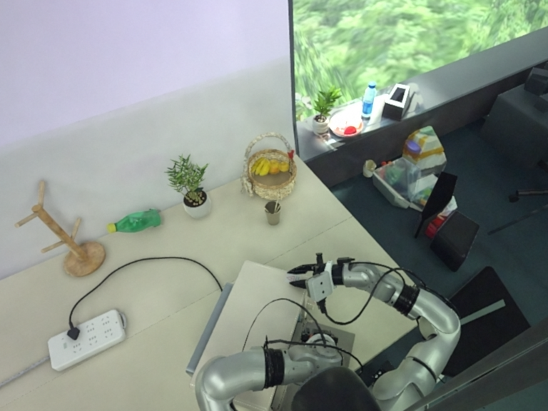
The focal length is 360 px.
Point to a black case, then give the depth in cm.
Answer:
(454,242), 178.3 cm

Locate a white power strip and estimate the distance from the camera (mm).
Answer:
(111, 325), 1008 mm

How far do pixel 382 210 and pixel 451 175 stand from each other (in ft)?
1.45

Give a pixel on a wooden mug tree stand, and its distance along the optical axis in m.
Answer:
[90, 260], 1.156 m

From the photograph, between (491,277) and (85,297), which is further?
(491,277)

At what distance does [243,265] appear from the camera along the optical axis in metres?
0.91

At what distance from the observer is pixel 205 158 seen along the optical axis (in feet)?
3.93

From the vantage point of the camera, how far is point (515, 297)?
5.760ft

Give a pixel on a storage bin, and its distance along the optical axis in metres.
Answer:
[397, 193], 2.078 metres

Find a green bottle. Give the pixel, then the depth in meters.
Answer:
(138,218), 1.155 meters

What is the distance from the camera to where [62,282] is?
1.13m

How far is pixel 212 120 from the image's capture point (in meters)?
1.11

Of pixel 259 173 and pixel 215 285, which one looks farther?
pixel 259 173

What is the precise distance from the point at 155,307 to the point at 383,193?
5.156 ft

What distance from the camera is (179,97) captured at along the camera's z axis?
1003 millimetres

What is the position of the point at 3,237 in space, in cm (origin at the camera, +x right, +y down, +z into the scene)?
(-74.5, 9.0, 106.5)

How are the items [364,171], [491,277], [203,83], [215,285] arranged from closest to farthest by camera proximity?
[203,83] → [215,285] → [491,277] → [364,171]

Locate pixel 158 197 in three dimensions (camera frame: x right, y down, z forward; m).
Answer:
(-0.376, -0.027, 1.223)

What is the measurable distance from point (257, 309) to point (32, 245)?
74.2cm

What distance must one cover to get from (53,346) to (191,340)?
35.1cm

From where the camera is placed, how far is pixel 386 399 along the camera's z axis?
1.991ft

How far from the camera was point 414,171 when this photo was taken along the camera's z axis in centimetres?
217.1

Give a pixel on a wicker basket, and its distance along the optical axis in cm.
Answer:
(263, 186), 116.6 cm
